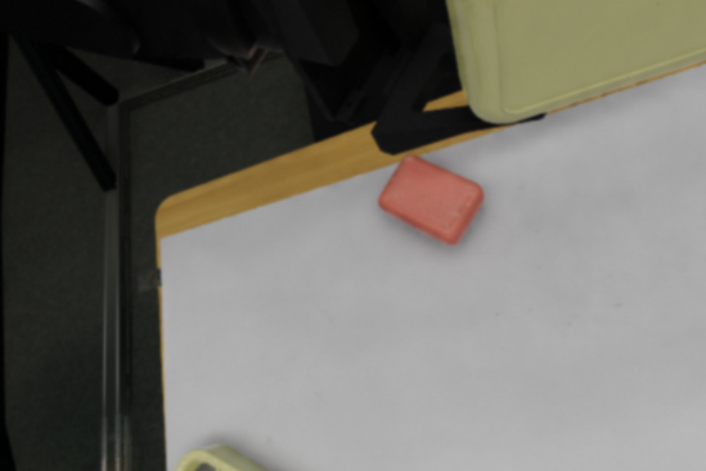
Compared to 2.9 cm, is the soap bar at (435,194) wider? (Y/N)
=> Y.
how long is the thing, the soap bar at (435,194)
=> About 7.8 cm.
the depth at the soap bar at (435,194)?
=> About 37.8 cm.
